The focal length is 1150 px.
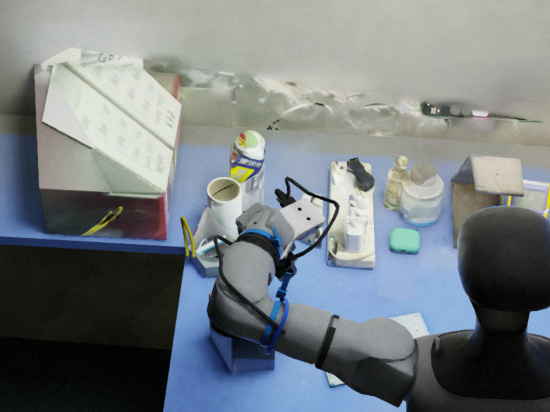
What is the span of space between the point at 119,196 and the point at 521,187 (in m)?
0.64

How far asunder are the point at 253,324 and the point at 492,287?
0.998 feet

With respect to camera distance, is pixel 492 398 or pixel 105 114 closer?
pixel 492 398

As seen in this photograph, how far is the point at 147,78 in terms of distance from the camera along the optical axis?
2.03m

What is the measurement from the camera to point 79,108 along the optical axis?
6.475 feet

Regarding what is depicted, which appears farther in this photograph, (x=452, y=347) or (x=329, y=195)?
(x=329, y=195)

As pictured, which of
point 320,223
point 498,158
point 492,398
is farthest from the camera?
point 498,158

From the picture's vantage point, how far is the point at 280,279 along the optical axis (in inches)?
63.83

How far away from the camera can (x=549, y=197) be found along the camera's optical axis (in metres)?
1.88

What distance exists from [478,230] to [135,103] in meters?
0.90

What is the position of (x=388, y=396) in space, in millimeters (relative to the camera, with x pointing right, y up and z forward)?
(134, -226, 1365)

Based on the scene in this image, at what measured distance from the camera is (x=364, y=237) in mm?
1891

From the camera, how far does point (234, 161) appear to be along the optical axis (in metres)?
1.87

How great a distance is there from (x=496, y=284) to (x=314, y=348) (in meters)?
0.26

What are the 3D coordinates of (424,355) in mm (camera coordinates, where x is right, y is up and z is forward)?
(175, -175, 1347)

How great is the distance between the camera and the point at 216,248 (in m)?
1.40

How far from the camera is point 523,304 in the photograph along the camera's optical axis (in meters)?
1.20
